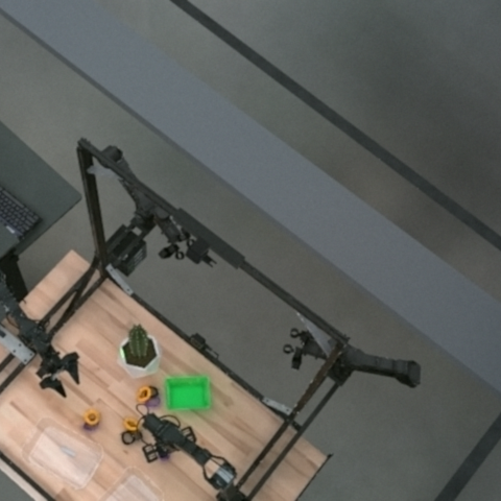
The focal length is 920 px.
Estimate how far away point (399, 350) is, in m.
4.349
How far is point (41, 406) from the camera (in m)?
3.318
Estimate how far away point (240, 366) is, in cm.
428.5
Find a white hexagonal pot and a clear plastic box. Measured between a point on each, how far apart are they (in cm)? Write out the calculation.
White hexagonal pot: pixel (145, 352), depth ≈ 322.7 cm
Clear plastic box: pixel (77, 472), depth ≈ 323.4 cm
Offset in the image plane ≈ 48.4 cm
Depth offset = 323.4 - 322.7 = 0.7 cm
Straight-line distance = √(offset in the image plane² + depth offset²) = √(48.4² + 0.7²) = 48.4 cm
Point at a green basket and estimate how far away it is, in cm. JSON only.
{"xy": [179, 395], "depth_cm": 335.3}
